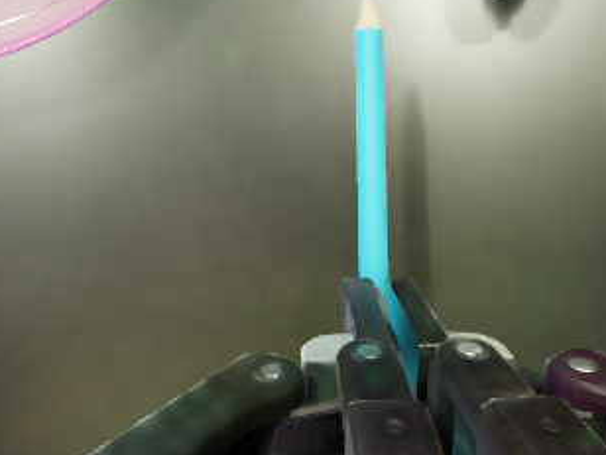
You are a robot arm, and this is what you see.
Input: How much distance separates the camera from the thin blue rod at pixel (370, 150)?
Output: 16.9 centimeters
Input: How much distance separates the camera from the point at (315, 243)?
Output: 20.9 centimeters
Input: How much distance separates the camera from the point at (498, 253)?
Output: 21.3 centimeters
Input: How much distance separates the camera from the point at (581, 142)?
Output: 21.6 centimeters
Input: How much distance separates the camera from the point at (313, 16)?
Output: 21.2 centimeters
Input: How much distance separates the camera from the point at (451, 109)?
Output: 21.4 centimeters
